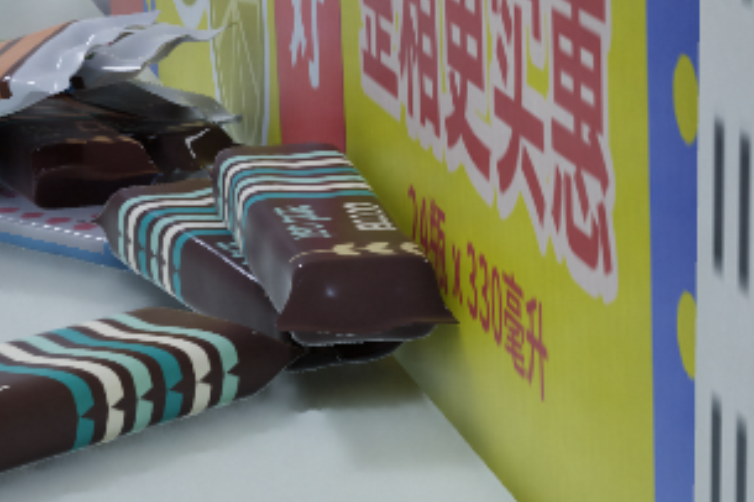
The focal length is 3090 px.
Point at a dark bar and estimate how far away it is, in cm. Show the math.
Pixel: (349, 248)
Edges: (257, 279), (388, 212)
Apparent span = √((388 − 257)² + (279 − 212)²) = 147 px
True span ≈ 3.0 cm
Distance = focal length × true span / apparent span = 3090 × 3.0 / 147 = 63.1 cm
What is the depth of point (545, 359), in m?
0.53
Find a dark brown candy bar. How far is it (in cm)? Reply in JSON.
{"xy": [156, 357], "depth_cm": 59.3}
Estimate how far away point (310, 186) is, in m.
0.65
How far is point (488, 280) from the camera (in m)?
0.56
